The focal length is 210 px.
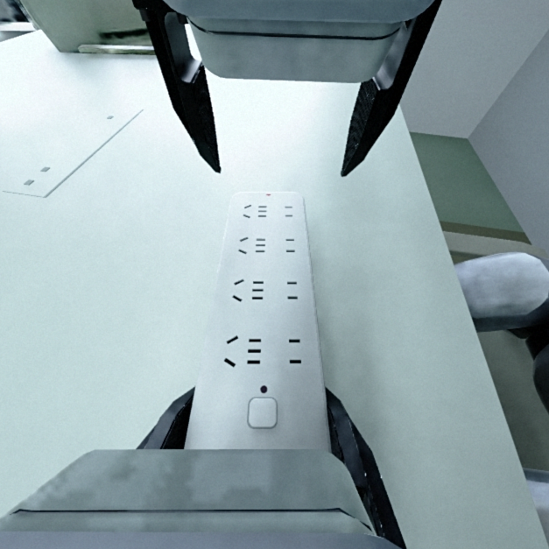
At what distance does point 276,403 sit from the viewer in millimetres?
106

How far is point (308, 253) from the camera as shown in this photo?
0.529ft

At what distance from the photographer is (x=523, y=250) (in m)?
0.389

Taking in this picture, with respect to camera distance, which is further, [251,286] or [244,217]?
[244,217]

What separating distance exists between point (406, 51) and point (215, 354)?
16.4cm

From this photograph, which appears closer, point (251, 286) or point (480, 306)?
point (251, 286)

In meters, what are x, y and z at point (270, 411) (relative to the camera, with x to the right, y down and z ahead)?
(-0.002, 0.067, 0.104)

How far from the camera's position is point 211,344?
0.124m

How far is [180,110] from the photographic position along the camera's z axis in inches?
4.43

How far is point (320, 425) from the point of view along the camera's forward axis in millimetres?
102

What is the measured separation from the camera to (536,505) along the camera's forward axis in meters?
0.173

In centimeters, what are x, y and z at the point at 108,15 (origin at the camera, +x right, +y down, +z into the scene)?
(-41.4, -64.3, 54.3)

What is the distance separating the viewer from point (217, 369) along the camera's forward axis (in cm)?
11.6

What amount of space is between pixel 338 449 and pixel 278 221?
152mm

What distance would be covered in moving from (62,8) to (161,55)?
2.752 feet

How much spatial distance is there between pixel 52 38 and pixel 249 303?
0.956 meters

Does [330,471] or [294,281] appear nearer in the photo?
[330,471]
